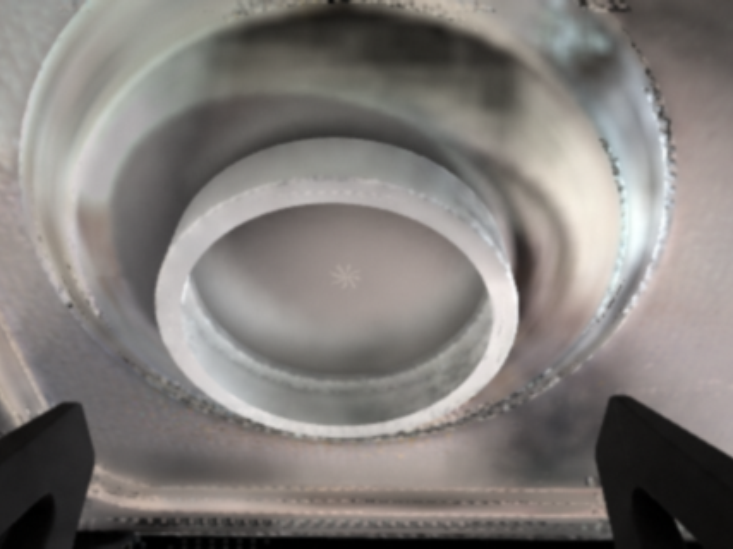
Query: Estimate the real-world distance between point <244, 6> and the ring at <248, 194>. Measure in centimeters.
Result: approximately 3.1 cm
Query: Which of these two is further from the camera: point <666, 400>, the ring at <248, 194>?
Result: point <666, 400>
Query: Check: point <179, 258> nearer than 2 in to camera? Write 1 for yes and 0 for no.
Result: 0
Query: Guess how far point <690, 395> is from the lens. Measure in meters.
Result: approximately 0.180 m
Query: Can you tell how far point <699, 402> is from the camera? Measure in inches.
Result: approximately 7.2 in
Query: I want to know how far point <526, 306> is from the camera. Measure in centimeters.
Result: approximately 14.8 cm
